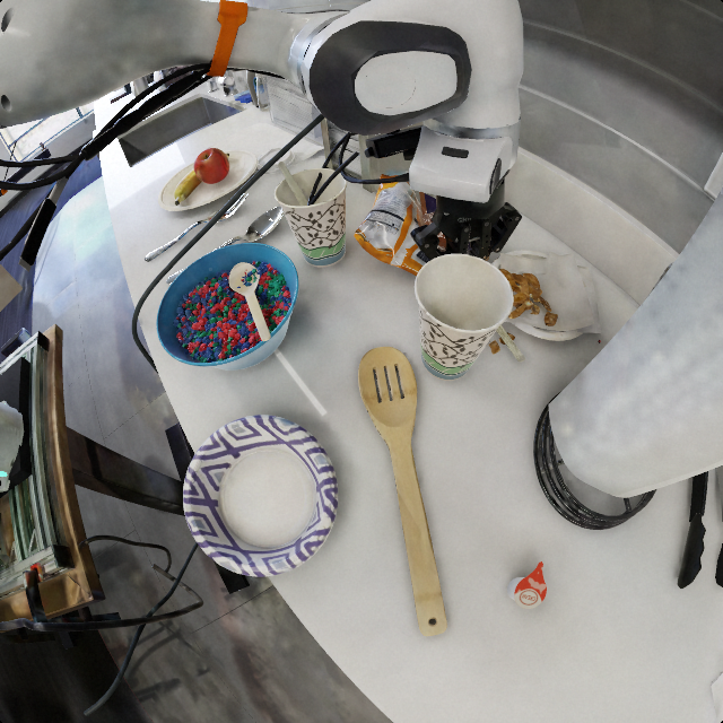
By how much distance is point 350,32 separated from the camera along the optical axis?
144mm

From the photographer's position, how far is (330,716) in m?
0.734

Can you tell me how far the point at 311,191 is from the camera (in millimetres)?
427

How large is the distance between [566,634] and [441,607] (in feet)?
0.456

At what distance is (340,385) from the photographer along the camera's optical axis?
37.7 cm

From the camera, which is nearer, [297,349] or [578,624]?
[578,624]

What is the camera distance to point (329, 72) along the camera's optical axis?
162mm

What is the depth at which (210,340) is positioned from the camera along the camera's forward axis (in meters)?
0.366

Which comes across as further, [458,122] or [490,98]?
[458,122]

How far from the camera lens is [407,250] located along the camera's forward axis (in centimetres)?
42.6

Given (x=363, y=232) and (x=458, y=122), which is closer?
(x=458, y=122)

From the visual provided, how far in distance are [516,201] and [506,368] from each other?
31.2 cm

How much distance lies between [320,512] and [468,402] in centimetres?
18.6

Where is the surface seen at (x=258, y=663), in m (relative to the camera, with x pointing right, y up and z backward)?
(-0.350, -1.022, -0.841)

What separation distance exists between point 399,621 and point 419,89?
415mm

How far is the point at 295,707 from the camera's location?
75.4 centimetres

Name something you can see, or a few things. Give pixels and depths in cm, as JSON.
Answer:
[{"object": "wooden slotted spatula", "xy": [386, 414], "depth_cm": 35.0}, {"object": "red apple", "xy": [205, 170], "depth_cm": 56.1}, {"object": "paper cup", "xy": [469, 289], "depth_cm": 33.5}, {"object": "patterned paper dish", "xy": [285, 513], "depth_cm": 31.2}]

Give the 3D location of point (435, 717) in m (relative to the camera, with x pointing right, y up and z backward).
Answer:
(0.069, -0.331, -0.200)
